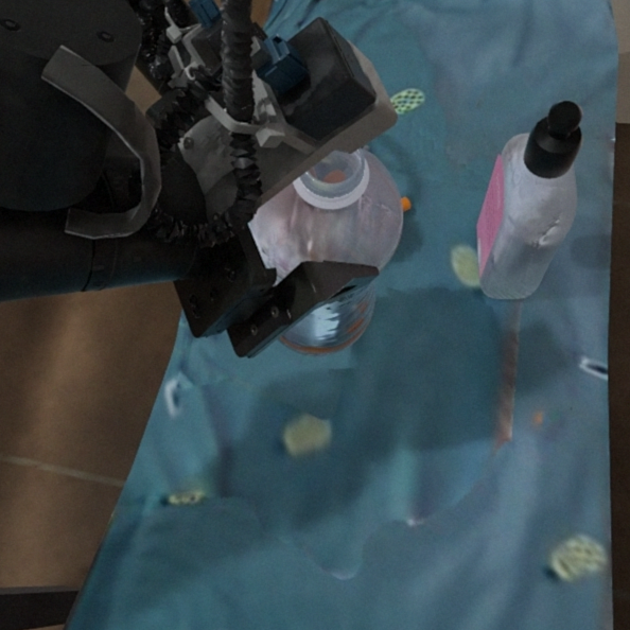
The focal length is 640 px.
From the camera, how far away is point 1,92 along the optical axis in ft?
0.57

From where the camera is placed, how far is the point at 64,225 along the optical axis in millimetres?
238

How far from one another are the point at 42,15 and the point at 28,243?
3.24 inches

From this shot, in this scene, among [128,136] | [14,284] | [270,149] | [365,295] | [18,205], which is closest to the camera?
[128,136]

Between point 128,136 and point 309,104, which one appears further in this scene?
point 309,104

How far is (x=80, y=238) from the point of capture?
24.2cm

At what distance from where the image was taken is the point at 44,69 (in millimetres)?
168

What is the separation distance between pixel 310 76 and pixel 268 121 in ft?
0.07

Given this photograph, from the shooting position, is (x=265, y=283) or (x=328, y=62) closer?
(x=328, y=62)

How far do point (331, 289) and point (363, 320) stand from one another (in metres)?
0.19

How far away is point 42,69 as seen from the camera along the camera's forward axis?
17.1cm

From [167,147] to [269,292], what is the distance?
88 millimetres

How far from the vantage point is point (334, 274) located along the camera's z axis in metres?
0.30

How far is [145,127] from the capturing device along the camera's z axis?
19.5 centimetres

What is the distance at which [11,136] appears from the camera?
0.610 feet

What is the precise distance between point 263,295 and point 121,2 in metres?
0.13

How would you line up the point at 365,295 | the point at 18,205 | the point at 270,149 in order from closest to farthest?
1. the point at 18,205
2. the point at 270,149
3. the point at 365,295

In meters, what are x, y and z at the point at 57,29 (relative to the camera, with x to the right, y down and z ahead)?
(-0.072, -0.080, 0.179)

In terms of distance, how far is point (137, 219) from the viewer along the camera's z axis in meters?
0.23

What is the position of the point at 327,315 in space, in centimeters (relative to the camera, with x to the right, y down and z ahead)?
(0.8, 0.0, 43.2)

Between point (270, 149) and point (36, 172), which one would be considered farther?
point (270, 149)

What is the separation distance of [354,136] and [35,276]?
133 millimetres

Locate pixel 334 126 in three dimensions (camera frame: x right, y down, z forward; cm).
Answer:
(0.7, -7.2, 24.4)
